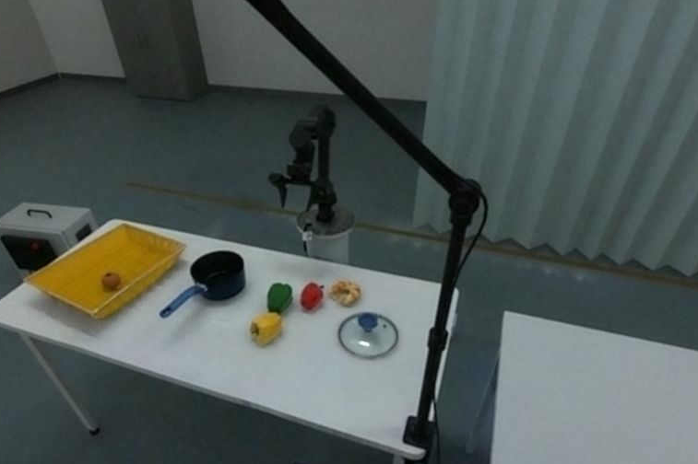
In reality, the clear glass lid is 0.17 meters wide.
Between the clear glass lid and the yellow basket at [132, 265], the one that lies farther from the camera is the yellow basket.
Seen from the camera, the black pot lies at a depth of 1.46 meters.
